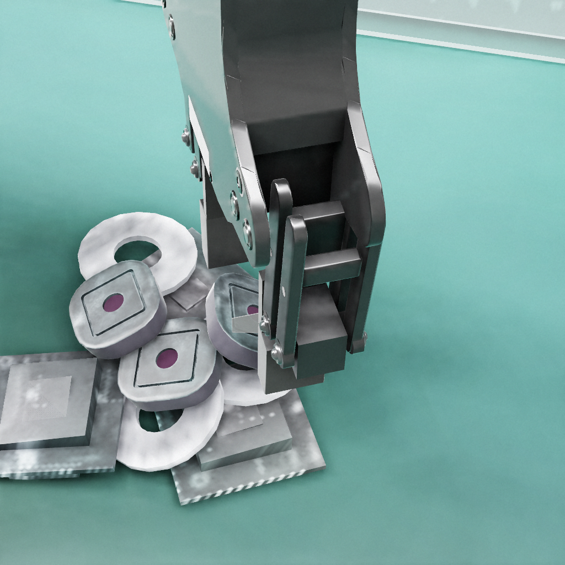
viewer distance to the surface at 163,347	0.28 metres
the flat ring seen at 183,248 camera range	0.32 metres
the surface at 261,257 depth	0.20 metres
